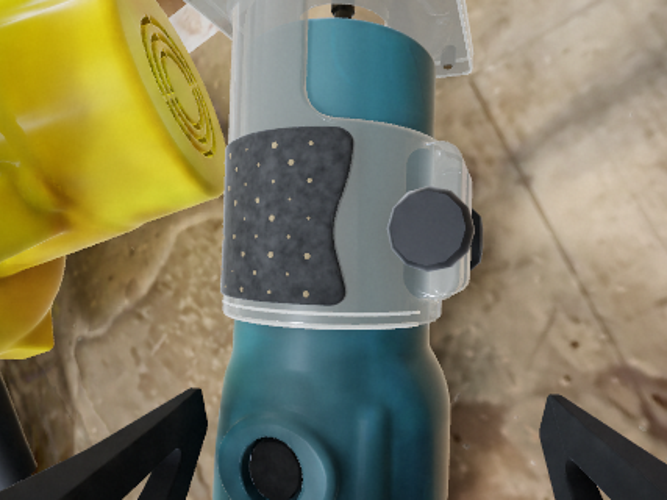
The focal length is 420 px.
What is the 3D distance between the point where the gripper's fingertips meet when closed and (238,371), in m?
0.038

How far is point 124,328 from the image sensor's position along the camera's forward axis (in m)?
0.221

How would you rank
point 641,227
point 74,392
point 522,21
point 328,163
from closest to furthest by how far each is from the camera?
point 328,163 < point 641,227 < point 522,21 < point 74,392

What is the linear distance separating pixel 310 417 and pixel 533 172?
116 millimetres

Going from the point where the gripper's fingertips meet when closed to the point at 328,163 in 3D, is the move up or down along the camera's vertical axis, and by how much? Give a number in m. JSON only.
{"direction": "up", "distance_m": 0.063}

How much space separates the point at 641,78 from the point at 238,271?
0.489ft

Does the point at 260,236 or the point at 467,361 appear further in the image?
the point at 467,361

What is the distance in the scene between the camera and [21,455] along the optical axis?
0.111 metres

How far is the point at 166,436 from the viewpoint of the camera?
94 mm

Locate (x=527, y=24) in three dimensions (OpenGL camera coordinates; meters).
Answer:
(0.074, 0.086, -0.154)

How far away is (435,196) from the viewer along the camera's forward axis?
97mm

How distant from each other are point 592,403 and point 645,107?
10.3cm

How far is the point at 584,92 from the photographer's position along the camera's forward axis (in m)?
0.144

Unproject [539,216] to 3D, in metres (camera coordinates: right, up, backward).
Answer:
(0.075, 0.012, -0.147)

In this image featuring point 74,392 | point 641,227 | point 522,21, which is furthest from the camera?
point 74,392

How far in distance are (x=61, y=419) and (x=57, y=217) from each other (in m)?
0.150

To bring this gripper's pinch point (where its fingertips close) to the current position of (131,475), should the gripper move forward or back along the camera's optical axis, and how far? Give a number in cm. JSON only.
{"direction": "back", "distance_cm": 2.7}

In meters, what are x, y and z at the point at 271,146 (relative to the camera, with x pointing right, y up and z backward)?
(-0.016, 0.026, -0.105)

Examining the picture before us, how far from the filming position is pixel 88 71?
0.398 feet

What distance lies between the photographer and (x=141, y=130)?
0.128 metres

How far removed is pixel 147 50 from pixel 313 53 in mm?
66

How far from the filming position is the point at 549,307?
144mm

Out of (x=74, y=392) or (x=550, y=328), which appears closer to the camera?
(x=550, y=328)

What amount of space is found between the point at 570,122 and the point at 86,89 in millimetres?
158

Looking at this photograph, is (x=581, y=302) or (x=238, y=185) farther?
(x=581, y=302)

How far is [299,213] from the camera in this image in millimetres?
102

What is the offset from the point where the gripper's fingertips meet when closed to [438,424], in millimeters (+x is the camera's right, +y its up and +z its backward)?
(18, -5, 0)
